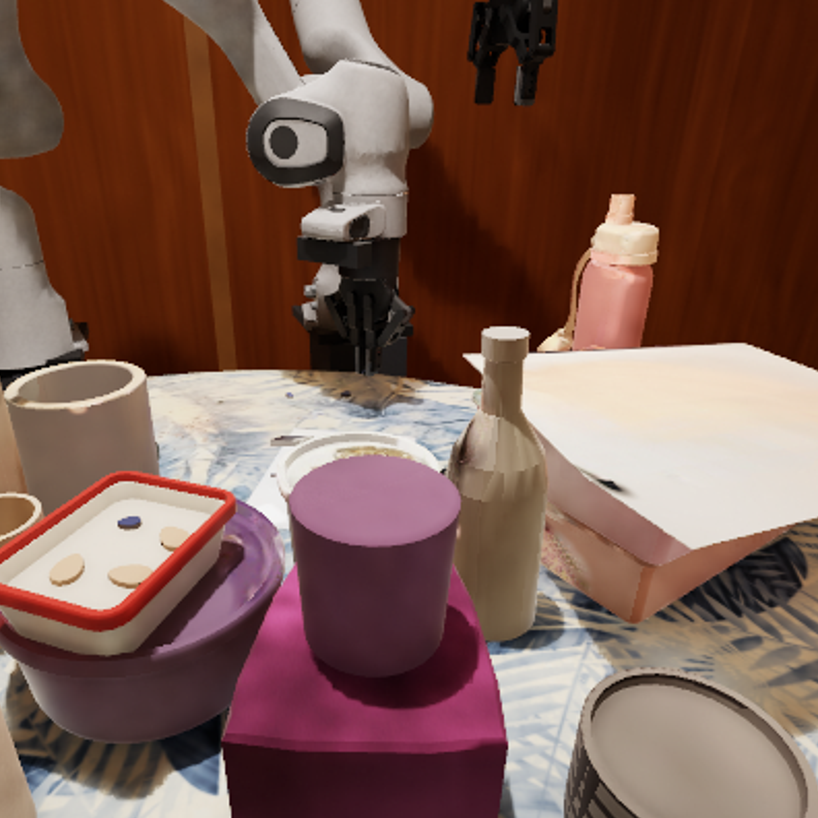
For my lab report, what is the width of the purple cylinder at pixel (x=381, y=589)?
approximately 0.075 m

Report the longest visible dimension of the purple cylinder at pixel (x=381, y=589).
approximately 0.111 m

